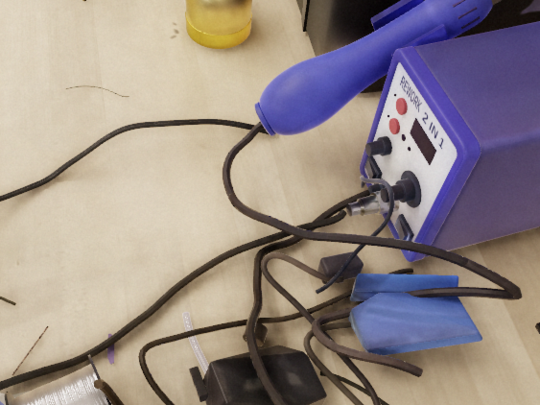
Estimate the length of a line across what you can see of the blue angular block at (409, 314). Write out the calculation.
True span ≈ 7.8 cm
Opposite edges: (350, 314), (468, 314)
Span in pixels = 468 − 350 = 118 px
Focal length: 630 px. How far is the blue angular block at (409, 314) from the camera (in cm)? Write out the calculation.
Distance from the camera = focal length × true span / span in pixels = 630 × 7.8 / 118 = 41.6 cm
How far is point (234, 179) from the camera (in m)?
0.524
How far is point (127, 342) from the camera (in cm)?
44.4
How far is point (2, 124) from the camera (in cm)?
55.0
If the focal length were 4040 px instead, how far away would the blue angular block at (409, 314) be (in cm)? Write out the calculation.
Distance from the camera = focal length × true span / span in pixels = 4040 × 7.8 / 118 = 267.1 cm
